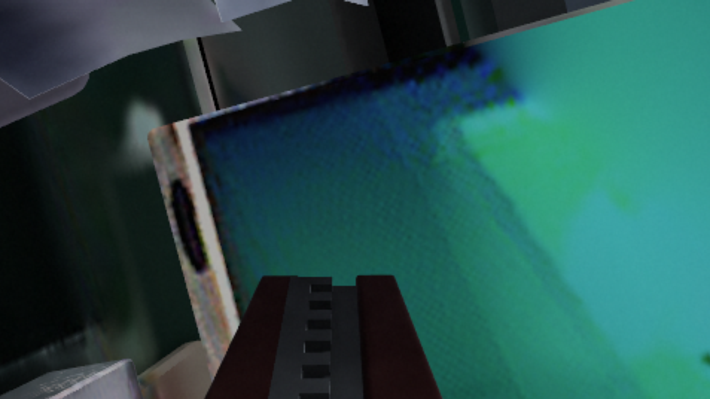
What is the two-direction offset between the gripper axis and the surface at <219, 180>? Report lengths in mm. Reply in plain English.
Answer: The in-plane displacement from the gripper axis to the surface at <219, 180> amounts to 55 mm to the left and 41 mm down.
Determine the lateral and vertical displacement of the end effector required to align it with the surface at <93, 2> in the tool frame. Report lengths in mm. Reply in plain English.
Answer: The move is 35 mm to the left and 36 mm up.
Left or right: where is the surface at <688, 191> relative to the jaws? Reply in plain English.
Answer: Right, judging by the image.
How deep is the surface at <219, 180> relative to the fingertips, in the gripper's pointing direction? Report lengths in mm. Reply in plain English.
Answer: I'd say 265 mm.
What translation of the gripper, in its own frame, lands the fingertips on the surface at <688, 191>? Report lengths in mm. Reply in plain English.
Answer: The hand-frame displacement from the fingertips to the surface at <688, 191> is 147 mm to the right, 37 mm down and 223 mm forward.
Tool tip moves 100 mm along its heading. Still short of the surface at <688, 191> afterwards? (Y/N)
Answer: Y.
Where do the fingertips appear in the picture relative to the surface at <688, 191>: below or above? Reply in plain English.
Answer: In the picture, the fingertips are below the surface at <688, 191>.
